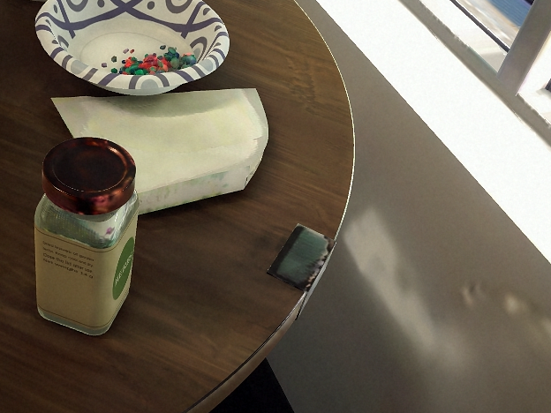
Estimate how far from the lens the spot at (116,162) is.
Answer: 35.1 cm.
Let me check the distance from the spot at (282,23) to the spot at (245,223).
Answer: 26.0 cm.
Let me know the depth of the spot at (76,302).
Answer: 38.1 cm.
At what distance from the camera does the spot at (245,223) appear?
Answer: 48.8 cm.
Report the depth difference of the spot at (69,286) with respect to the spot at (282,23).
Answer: -30.3 cm.
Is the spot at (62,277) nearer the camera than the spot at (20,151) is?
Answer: Yes.
